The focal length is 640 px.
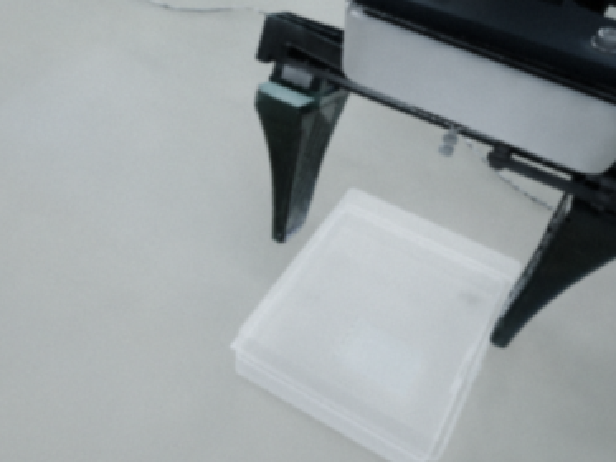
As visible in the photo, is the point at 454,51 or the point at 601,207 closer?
the point at 454,51

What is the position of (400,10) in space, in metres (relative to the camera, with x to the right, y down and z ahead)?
(0.022, -0.054, 0.158)

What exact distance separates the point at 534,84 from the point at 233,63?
0.32 meters

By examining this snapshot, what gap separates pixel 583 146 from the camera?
0.15 m

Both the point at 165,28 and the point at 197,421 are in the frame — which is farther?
the point at 165,28

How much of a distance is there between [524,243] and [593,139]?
208 mm

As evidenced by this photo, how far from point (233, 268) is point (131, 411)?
8.7cm

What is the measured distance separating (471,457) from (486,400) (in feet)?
0.10

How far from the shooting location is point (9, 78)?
398 millimetres

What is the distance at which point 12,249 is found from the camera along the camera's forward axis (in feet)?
1.00

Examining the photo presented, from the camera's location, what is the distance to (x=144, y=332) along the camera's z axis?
11.13 inches

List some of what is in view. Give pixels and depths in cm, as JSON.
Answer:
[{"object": "clear case", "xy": [407, 348], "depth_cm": 26.0}]

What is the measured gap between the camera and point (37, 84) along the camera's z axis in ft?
1.30

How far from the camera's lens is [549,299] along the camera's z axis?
0.797ft

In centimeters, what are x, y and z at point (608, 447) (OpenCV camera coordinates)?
(12.5, 9.1, 27.4)

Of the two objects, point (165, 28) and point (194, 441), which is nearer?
point (194, 441)

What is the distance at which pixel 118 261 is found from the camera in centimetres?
30.8

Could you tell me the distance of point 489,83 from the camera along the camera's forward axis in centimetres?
15.4
